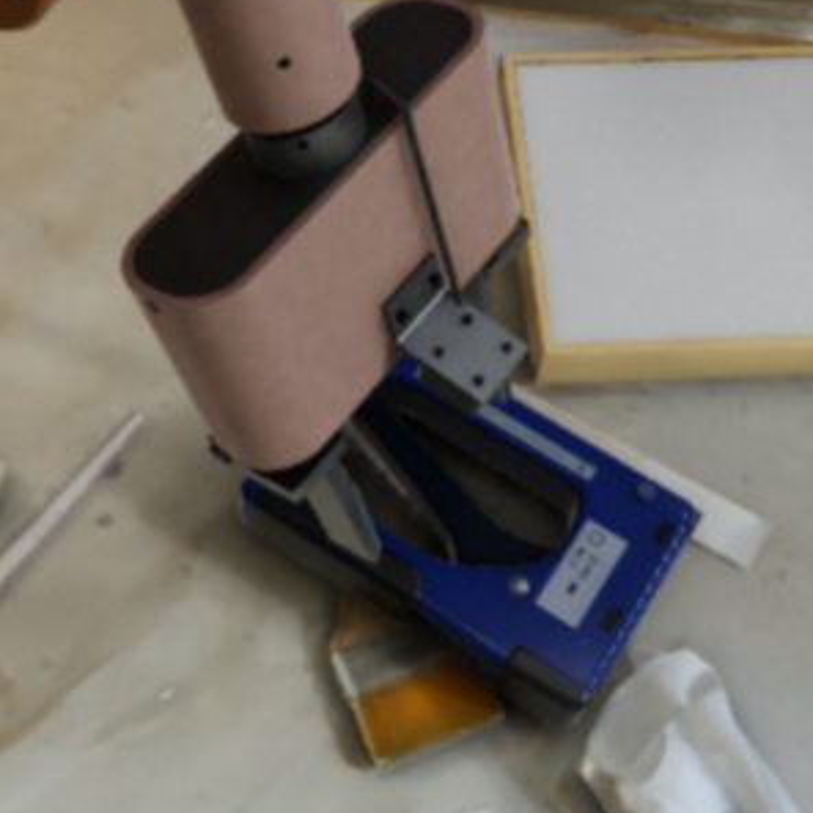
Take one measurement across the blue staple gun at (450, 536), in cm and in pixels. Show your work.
Physical span ≈ 11.2 cm
Edge pixels: (398, 623), (528, 406)
Span in pixels = √((528 − 398)² + (623 − 406)²) = 253 px
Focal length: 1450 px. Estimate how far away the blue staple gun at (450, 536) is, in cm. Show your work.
Distance = focal length × physical span ÷ span in pixels = 1450 × 11.2 ÷ 253 = 64.2 cm
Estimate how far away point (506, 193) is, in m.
0.500
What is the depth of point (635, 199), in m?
0.696
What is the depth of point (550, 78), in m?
0.732
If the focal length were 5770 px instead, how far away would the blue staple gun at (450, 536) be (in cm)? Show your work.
Distance = focal length × physical span ÷ span in pixels = 5770 × 11.2 ÷ 253 = 255.4 cm
